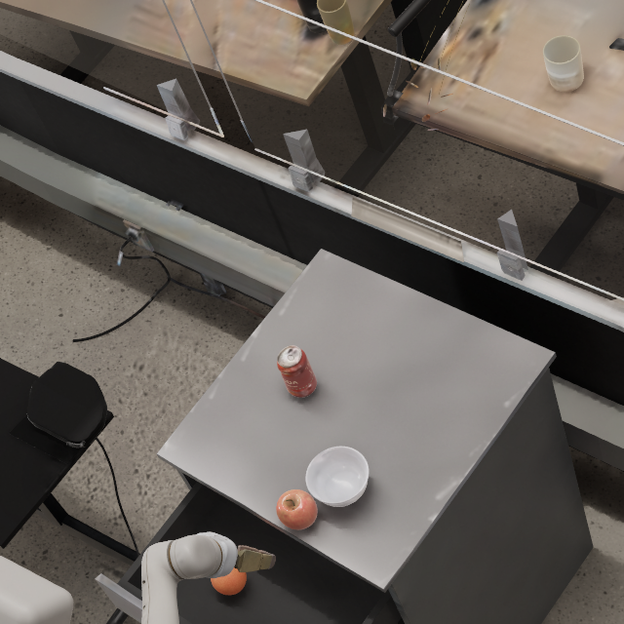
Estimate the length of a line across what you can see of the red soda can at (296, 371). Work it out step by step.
Physical size ≈ 6.4 cm
Edge pixels: (282, 377), (311, 365)
Size in the image = √((311 - 282)² + (377 - 365)²) = 31 px
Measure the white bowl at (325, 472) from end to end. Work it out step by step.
Physical size ≈ 12.6 cm
Edge pixels: (306, 476), (368, 476)
Size in the image = 368 - 306 = 62 px
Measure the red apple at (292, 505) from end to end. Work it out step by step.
Physical size ≈ 8.5 cm
Edge pixels: (281, 494), (311, 524)
Size in the image = √((311 - 281)² + (524 - 494)²) = 42 px
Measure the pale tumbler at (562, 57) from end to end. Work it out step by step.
Physical size ≈ 13.3 cm
Edge pixels: (559, 35), (567, 91)
Size in the image = √((567 - 559)² + (91 - 35)²) = 57 px
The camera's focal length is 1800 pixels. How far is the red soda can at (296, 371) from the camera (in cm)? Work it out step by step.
Depth = focal length · physical size / size in the image = 1800 · 6.4 / 31 = 371.6 cm
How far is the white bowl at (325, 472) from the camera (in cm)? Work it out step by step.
Depth = focal length · physical size / size in the image = 1800 · 12.6 / 62 = 365.8 cm
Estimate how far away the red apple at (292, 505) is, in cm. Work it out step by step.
Depth = focal length · physical size / size in the image = 1800 · 8.5 / 42 = 364.3 cm
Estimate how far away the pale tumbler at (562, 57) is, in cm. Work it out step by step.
Depth = focal length · physical size / size in the image = 1800 · 13.3 / 57 = 420.0 cm
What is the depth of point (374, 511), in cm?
362.1
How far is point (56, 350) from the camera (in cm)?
515.3
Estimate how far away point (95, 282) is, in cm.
525.5
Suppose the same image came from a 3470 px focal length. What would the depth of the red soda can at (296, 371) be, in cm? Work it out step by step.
Depth = focal length · physical size / size in the image = 3470 · 6.4 / 31 = 716.4 cm
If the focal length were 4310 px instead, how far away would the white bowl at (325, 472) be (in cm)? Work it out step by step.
Depth = focal length · physical size / size in the image = 4310 · 12.6 / 62 = 875.9 cm
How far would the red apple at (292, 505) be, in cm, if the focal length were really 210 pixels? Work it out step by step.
Depth = focal length · physical size / size in the image = 210 · 8.5 / 42 = 42.5 cm
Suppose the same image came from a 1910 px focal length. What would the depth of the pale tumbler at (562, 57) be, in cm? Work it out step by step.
Depth = focal length · physical size / size in the image = 1910 · 13.3 / 57 = 445.7 cm
